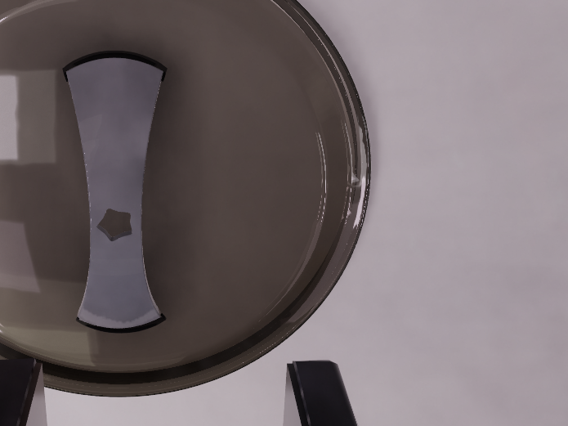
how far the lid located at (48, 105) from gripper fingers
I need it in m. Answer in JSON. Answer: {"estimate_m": 0.070}
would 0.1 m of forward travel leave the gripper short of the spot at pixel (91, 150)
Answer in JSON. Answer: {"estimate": false}
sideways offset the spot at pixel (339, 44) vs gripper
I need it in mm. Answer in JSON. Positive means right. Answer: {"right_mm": 37}
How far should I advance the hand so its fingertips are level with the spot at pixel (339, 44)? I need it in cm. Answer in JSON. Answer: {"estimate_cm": 7.3}
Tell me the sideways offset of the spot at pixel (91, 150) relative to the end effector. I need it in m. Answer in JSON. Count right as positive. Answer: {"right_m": -0.015}
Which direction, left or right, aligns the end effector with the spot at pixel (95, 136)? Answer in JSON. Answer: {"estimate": "left"}
